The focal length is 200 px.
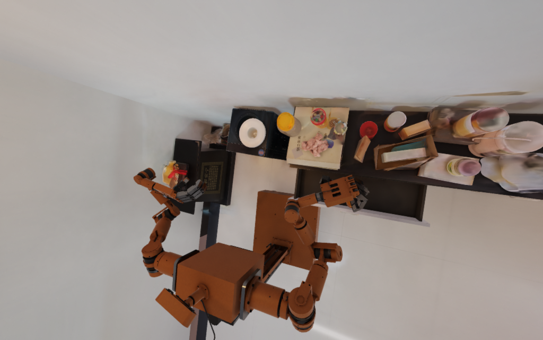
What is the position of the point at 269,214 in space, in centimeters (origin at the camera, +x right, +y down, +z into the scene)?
(-2.2, 41.4, 191.0)

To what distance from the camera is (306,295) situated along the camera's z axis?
758mm

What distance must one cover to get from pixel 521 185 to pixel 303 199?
2.848 feet

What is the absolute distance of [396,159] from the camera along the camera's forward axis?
92.1 cm

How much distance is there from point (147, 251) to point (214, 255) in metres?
0.349

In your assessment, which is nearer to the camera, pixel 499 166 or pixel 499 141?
pixel 499 141

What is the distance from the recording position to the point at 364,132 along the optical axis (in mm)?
1014

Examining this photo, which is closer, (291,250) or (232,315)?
(232,315)

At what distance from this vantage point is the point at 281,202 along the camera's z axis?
186.4cm

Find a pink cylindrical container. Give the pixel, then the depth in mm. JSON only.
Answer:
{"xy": [525, 136], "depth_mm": 678}

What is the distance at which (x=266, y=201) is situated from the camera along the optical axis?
6.294 ft

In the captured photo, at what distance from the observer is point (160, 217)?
1.335 metres

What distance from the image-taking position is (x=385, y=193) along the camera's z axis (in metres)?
1.149

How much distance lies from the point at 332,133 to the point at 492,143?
60.1cm

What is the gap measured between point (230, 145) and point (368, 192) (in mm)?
847

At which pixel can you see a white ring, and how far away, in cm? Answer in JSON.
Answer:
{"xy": [252, 128], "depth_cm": 126.6}

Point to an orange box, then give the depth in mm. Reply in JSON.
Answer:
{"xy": [405, 132], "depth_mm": 896}

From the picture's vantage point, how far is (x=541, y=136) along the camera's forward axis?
2.178ft

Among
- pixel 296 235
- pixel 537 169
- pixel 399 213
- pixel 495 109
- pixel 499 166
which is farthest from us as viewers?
pixel 296 235

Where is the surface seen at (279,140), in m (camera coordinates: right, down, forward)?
(0.052, -0.200, 1.391)
